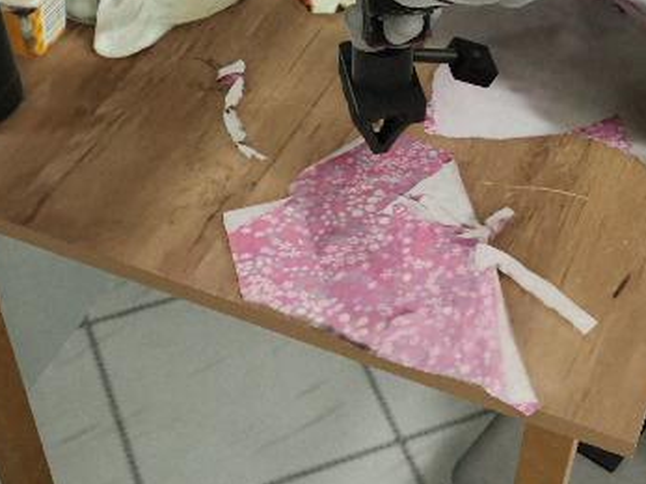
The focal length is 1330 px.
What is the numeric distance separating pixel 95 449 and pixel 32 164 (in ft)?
2.633

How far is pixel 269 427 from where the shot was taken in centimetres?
207.9

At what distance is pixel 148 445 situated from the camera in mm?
2061

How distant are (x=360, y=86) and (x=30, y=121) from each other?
37.0cm

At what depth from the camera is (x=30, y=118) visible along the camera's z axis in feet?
4.603

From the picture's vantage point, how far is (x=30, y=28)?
1.423 metres

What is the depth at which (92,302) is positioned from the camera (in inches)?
87.75

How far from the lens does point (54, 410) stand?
2105mm

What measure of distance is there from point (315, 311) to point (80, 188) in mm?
281

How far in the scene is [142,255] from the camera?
4.202 ft

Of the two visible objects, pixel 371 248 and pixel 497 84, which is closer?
pixel 371 248

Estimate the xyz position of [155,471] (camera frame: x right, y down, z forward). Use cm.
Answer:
(-25.0, 34.5, 203.1)

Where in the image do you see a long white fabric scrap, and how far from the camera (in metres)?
[231, 123], 1.393 metres

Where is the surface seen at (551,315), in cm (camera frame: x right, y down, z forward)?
(21.3, 6.9, 123.0)

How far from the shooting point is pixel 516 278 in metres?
1.254

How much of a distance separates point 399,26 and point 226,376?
1.133m
